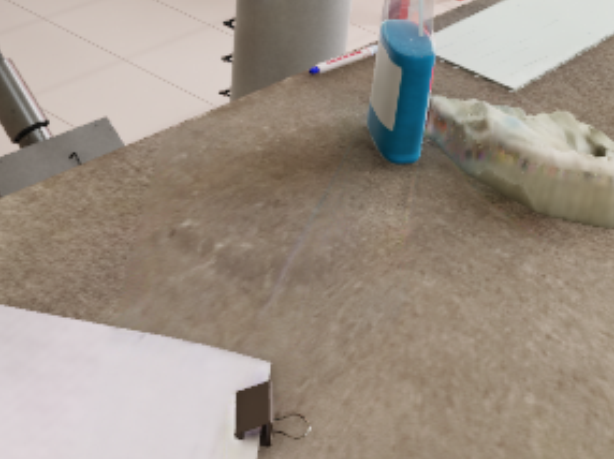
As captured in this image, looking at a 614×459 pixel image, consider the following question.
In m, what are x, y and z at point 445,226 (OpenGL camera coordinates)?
(0.126, 0.003, -1.134)

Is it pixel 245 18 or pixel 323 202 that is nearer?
pixel 323 202

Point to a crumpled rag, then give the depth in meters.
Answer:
(574, 181), 1.145 meters

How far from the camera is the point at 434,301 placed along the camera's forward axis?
3.413 ft

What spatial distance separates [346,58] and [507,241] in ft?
1.154

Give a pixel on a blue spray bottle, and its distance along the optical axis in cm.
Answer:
(404, 116), 118.0 cm

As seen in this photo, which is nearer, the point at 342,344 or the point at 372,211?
the point at 342,344

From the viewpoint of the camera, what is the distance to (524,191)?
1.166 meters

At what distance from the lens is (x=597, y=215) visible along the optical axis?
1149mm

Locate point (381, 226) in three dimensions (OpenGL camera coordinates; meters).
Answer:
(0.067, 0.003, -1.125)

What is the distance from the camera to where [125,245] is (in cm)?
106.8

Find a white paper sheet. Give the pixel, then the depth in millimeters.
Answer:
(91, 457), 856 millimeters

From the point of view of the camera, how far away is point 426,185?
3.900 feet

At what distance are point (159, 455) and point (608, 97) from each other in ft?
2.408

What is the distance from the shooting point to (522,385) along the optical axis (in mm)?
963

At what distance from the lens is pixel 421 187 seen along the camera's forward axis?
118.5cm

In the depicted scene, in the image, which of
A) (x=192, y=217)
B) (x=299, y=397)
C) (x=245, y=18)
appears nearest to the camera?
(x=299, y=397)

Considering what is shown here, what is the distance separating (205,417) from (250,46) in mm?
860

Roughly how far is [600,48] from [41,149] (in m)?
0.665

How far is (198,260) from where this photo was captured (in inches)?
41.69
